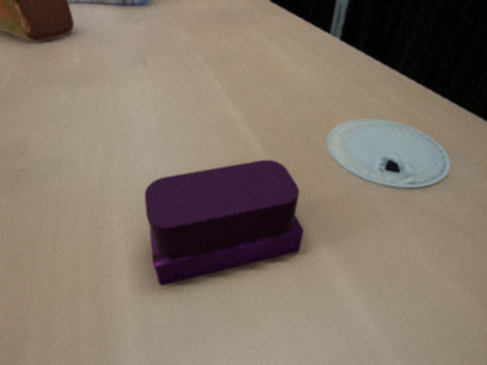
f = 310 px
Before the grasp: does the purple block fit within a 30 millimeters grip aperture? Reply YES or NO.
NO

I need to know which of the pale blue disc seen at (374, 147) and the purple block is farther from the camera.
the pale blue disc

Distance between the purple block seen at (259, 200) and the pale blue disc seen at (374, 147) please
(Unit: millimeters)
119 millimeters

